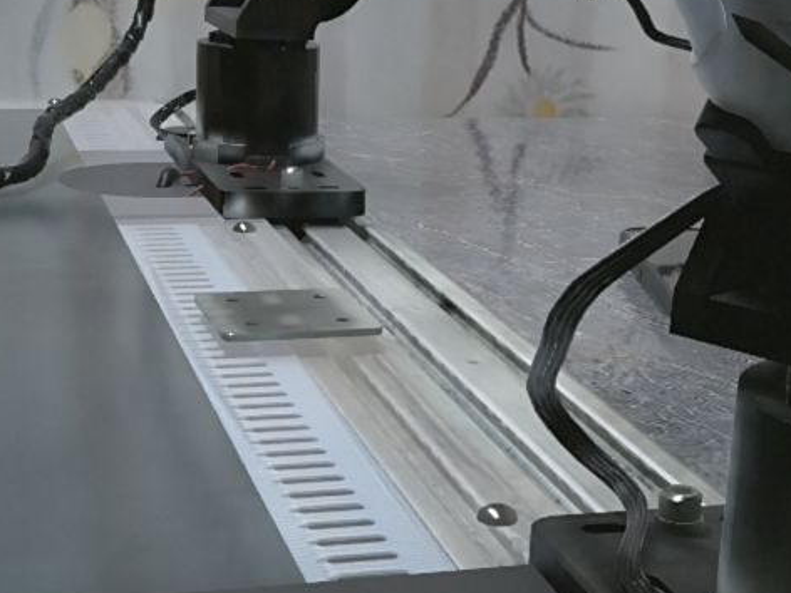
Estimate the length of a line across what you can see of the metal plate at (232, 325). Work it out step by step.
Real span ≈ 6.0 cm
Edge pixels: (204, 317), (368, 311)
Span in pixels = √((368 - 204)² + (317 - 311)²) = 164 px
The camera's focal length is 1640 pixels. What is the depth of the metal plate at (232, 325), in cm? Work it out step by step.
Distance from the camera = focal length · real span / span in pixels = 1640 · 6.0 / 164 = 60.0 cm
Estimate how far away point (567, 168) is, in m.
0.992
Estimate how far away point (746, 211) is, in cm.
29.4
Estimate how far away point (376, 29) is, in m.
1.202
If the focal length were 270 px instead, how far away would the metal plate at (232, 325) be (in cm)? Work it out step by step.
Distance from the camera = focal length · real span / span in pixels = 270 · 6.0 / 164 = 9.9 cm
